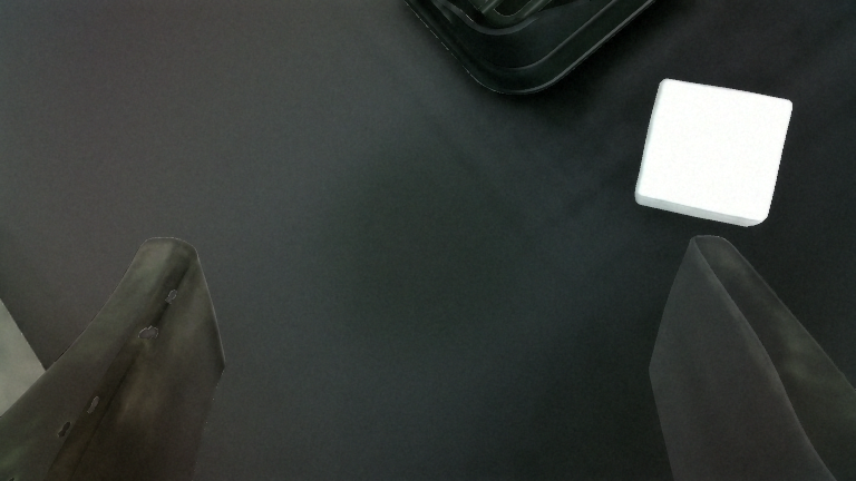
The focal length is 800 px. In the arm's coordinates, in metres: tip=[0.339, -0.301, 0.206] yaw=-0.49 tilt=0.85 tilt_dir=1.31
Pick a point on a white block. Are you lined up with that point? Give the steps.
White block: pixel (688, 159)
Going straight down, the gripper lands at: (551, 296)
Offset right in the picture ~ 0.039 m
Offset up in the picture ~ 0.035 m
Picture right, in the arm's axes = (cos(yaw), sin(yaw)) = (cos(-0.49), sin(-0.49)) = (0.882, -0.471)
Picture up, in the arm's axes = (-sin(yaw), cos(yaw)) = (0.471, 0.882)
Move = offset right * picture right + offset up * picture up = 0.039 * (0.882, -0.471) + 0.035 * (0.471, 0.882) = (0.051, 0.013) m
Target = tip + move = (0.339, -0.301) + (0.051, 0.013) = (0.390, -0.288) m
Length of the move = sqrt(0.051**2 + 0.013**2) = 0.053 m
Lined up (within 0.02 m)? 0.053 >= 0.02, so no
